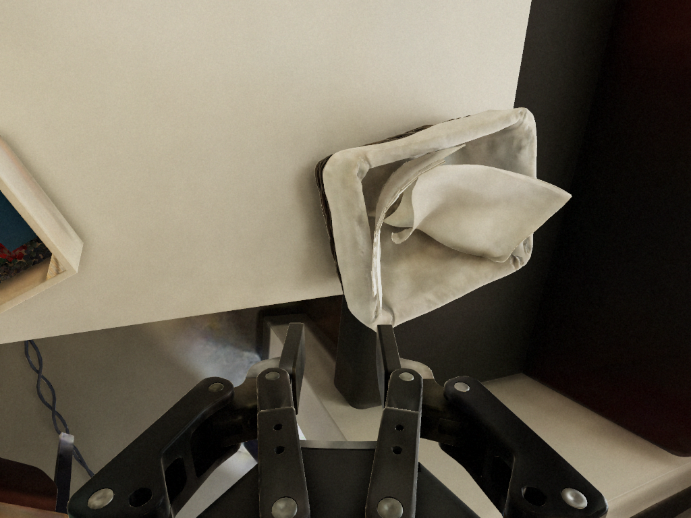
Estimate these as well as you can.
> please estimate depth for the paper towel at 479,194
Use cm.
35.0 centimeters.
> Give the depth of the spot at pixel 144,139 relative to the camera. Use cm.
30.6 centimeters.
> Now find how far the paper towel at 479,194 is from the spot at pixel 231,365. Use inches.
40.2 inches.
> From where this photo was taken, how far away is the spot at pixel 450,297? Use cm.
36.8 centimeters.
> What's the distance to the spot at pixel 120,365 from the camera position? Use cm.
106.8 centimeters.
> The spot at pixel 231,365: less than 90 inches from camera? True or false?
True.
